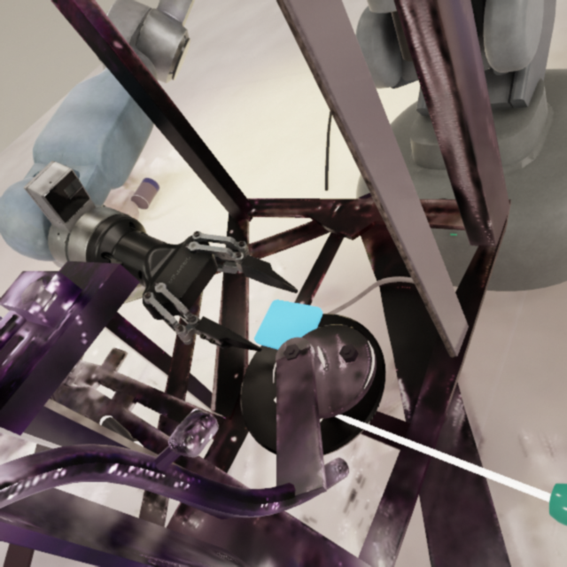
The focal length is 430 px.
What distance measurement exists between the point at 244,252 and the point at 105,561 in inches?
11.52

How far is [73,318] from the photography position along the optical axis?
0.16m

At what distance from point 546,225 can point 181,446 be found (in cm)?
81.3

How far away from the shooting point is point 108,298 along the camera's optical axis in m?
0.17

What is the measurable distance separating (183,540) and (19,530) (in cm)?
15.4

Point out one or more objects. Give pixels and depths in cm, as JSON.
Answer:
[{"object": "dark tin", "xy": [142, 198], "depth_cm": 197.8}, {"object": "green handled screwdriver", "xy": [560, 490], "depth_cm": 21.1}]

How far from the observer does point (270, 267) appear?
0.40 metres

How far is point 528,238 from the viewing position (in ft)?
2.60

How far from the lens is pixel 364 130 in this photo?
0.20 metres

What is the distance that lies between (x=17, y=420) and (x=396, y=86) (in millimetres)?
844

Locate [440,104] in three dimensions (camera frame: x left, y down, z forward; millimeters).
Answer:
(-109, -125, 302)

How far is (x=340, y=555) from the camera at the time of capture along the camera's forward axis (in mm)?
298

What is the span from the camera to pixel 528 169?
0.83 metres

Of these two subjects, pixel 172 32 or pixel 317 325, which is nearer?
pixel 317 325

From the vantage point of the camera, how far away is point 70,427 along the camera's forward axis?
0.21 meters

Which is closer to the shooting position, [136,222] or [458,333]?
[458,333]

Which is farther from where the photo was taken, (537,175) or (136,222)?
(537,175)

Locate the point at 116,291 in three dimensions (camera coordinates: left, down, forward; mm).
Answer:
(64, 3, 168)
